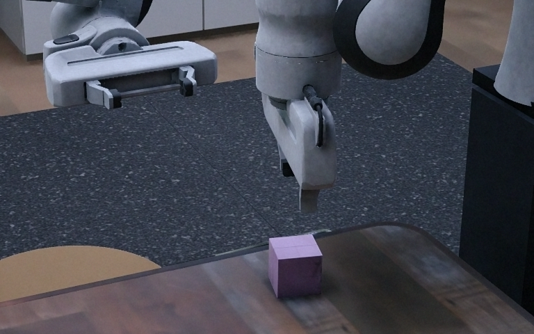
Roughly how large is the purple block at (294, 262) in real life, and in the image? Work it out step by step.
True span ≈ 6.8 cm
Edge pixels: (292, 236), (298, 296)
Span in pixels = √((298 - 292)² + (296 - 236)²) = 60 px
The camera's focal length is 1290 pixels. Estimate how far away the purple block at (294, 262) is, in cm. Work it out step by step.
Distance = focal length · true span / span in pixels = 1290 · 6.8 / 60 = 146.2 cm
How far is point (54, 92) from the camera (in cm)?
145.0
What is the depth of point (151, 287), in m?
1.427
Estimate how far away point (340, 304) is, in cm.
139.7
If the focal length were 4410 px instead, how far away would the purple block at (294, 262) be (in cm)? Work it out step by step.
Distance = focal length · true span / span in pixels = 4410 · 6.8 / 60 = 499.8 cm
